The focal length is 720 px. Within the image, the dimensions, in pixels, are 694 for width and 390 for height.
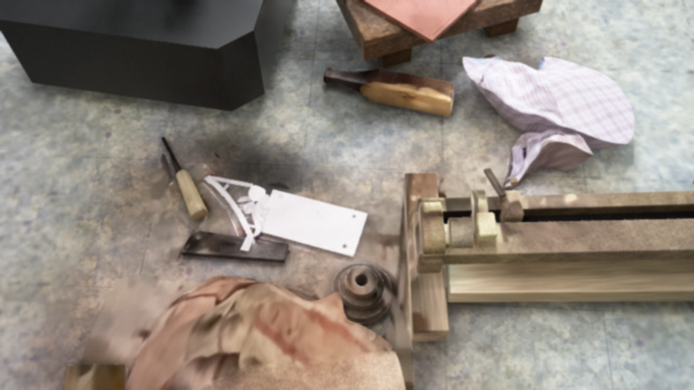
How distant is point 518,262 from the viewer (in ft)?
4.58

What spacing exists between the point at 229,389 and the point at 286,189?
0.46 metres

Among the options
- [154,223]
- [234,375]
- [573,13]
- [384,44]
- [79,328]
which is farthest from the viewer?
[573,13]

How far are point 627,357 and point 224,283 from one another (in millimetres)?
801

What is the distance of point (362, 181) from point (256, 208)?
24.1 centimetres

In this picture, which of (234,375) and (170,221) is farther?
(170,221)

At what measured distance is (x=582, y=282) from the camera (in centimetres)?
141.3

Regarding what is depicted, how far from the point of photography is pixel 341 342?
1359mm

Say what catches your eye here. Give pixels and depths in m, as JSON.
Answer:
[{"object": "low wooden platform", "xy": [390, 43], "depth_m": 1.658}, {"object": "purple checked cloth", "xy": [586, 110], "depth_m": 1.561}, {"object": "white panel", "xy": [292, 216], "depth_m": 1.543}, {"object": "wooden mallet", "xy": [396, 89], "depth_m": 1.652}, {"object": "stepped pulley", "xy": [360, 308], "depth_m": 1.398}]

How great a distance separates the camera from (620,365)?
4.527 feet

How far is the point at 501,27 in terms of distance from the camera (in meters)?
1.77

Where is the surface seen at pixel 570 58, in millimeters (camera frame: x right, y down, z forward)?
(547, -335, 1765)

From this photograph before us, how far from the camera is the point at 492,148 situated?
1.63m

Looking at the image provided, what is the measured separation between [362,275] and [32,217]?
28.84 inches

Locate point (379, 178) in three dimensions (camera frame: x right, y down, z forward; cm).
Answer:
(7.1, -3.7, 159.6)

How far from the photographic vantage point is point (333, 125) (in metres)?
1.67

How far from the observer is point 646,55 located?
69.60 inches

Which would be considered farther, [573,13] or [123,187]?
[573,13]
